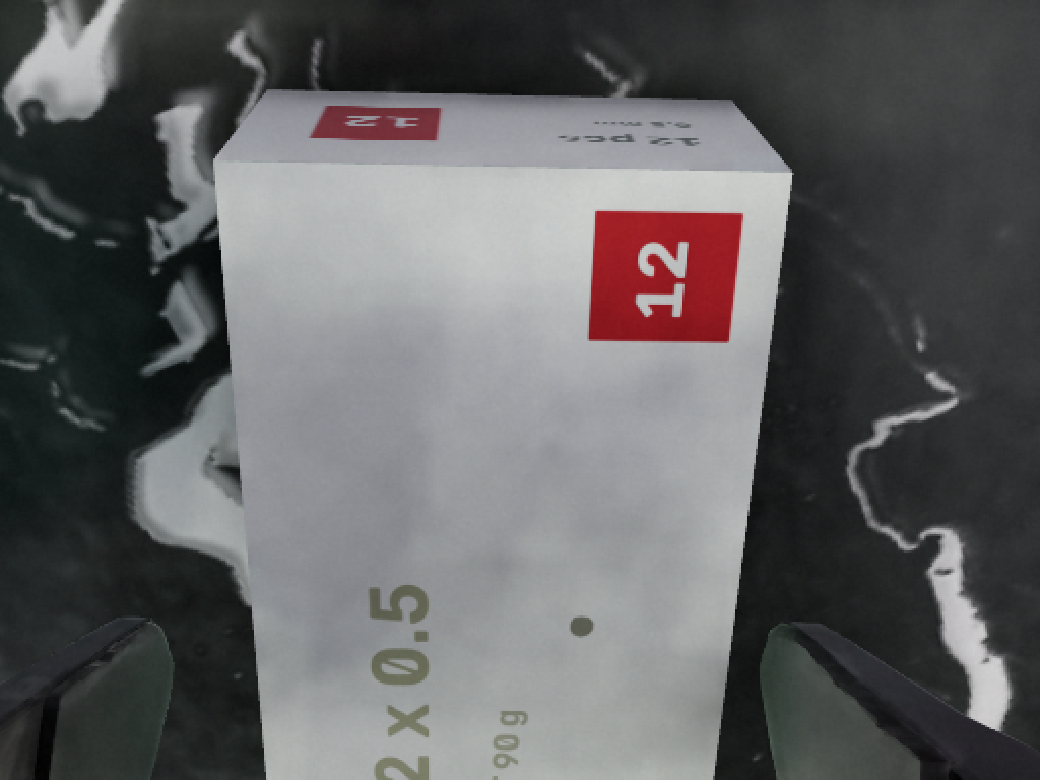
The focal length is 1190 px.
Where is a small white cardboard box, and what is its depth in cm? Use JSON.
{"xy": [425, 555], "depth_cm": 13.4}
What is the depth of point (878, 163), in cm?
14.8
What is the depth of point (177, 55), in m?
0.140
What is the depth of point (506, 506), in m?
0.131
